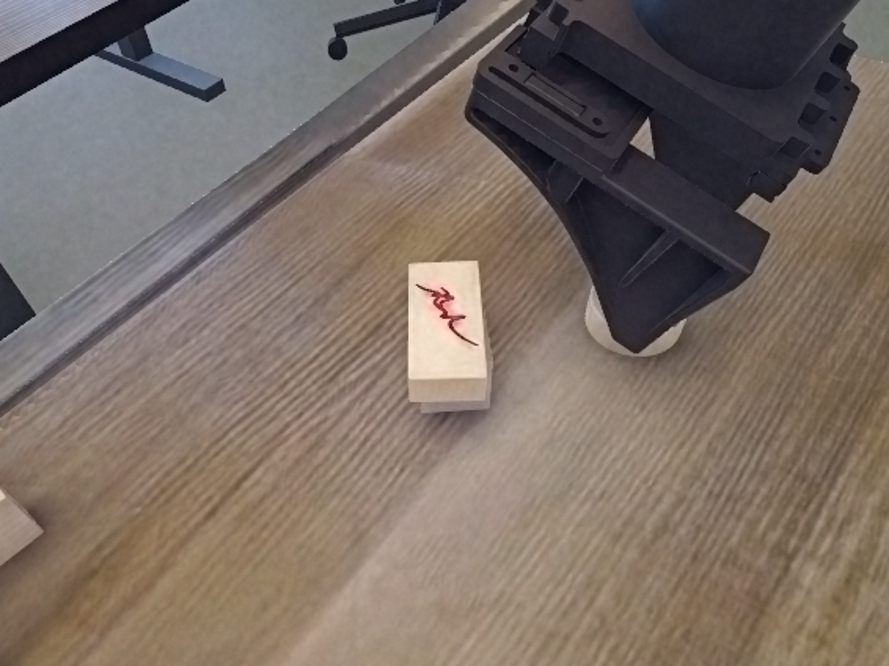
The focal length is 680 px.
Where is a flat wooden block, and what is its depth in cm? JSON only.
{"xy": [435, 371], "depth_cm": 24.2}
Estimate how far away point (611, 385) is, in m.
0.29
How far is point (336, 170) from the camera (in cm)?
39.8
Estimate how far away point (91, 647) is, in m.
0.24
